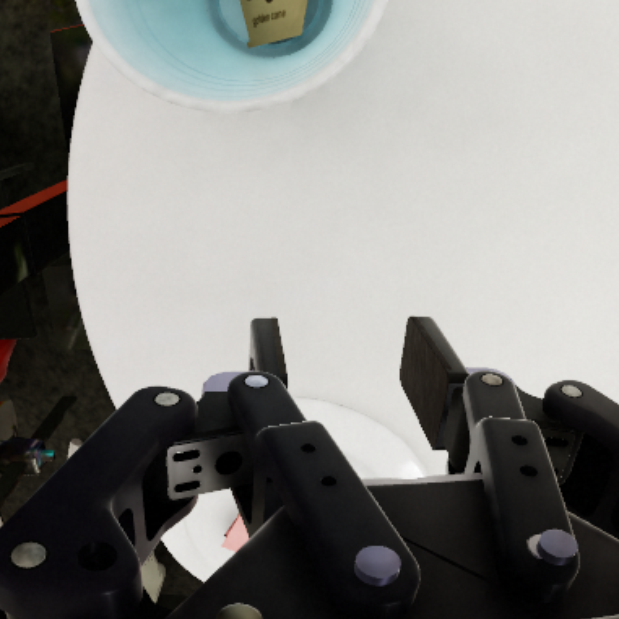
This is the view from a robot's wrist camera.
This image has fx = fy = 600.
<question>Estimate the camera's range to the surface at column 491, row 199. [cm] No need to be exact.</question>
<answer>Somewhere near 29 centimeters.</answer>
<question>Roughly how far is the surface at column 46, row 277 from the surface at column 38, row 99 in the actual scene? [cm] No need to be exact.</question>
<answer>The distance is about 32 centimeters.</answer>
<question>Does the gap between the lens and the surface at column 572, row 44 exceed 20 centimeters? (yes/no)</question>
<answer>yes</answer>
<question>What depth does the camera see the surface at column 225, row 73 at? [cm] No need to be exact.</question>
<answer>Somewhere near 21 centimeters.</answer>
